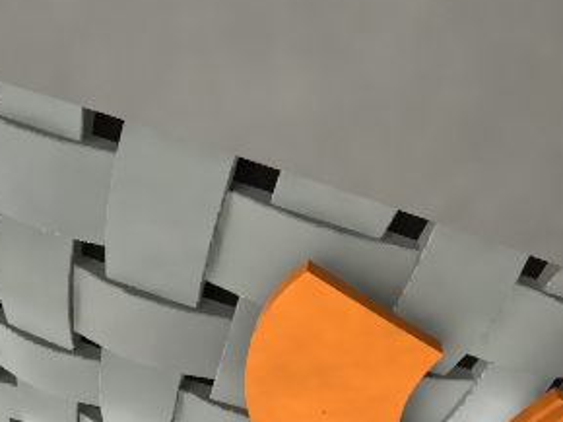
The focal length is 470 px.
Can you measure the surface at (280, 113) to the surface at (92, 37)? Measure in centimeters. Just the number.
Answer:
3.9
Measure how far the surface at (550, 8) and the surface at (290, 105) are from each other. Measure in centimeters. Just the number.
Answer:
5.0
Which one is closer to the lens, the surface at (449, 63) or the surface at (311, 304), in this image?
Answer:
surface at (449, 63)
